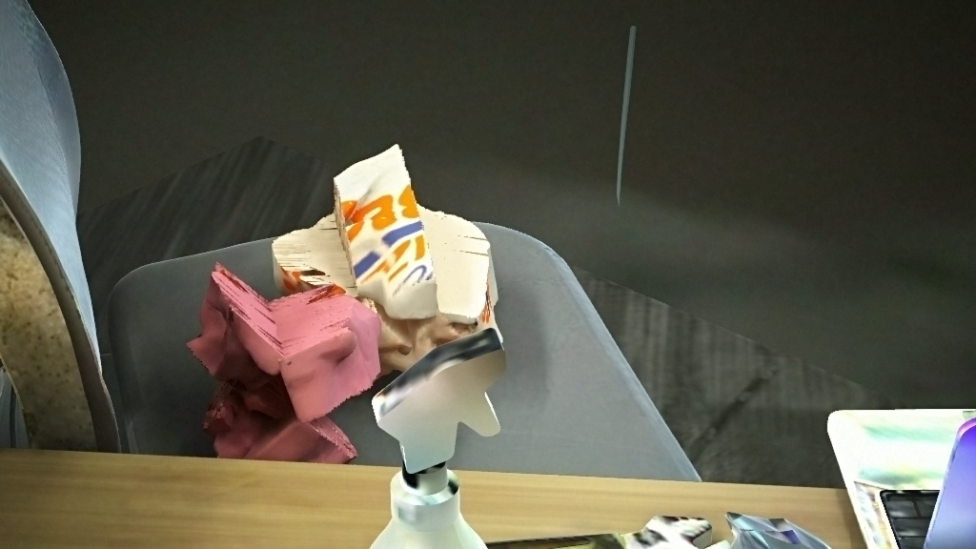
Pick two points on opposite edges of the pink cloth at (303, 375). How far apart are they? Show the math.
Physical span ≈ 13.0 cm
Endpoints: (193, 355), (370, 387)
Span in the image = √((370 − 193)² + (387 − 355)²) = 180 px
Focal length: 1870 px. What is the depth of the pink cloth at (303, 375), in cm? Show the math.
Depth = focal length × physical span / span in the image = 1870 × 13.0 / 180 = 135.1 cm
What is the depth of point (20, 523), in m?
1.096
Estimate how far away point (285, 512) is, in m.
1.106
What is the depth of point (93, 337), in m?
1.232
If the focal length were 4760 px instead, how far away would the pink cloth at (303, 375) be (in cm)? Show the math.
Depth = focal length × physical span / span in the image = 4760 × 13.0 / 180 = 343.8 cm
